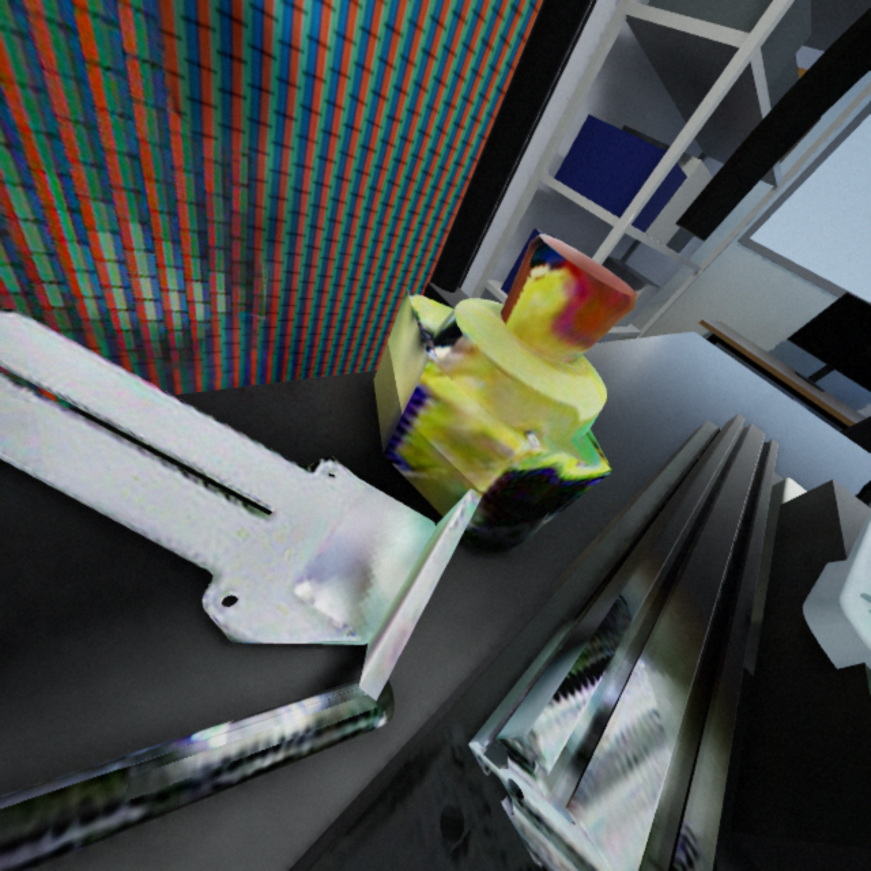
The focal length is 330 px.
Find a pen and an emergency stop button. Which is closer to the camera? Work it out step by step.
Pen: pixel (70, 804), depth ≈ 5.5 cm
Emergency stop button: pixel (521, 421), depth ≈ 10.6 cm
Depths: 5.5 < 10.6
Answer: pen
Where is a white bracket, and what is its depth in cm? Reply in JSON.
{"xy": [364, 557], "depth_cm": 10.8}
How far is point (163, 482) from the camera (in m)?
0.099
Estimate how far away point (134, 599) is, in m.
0.083
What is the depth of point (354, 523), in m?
0.115
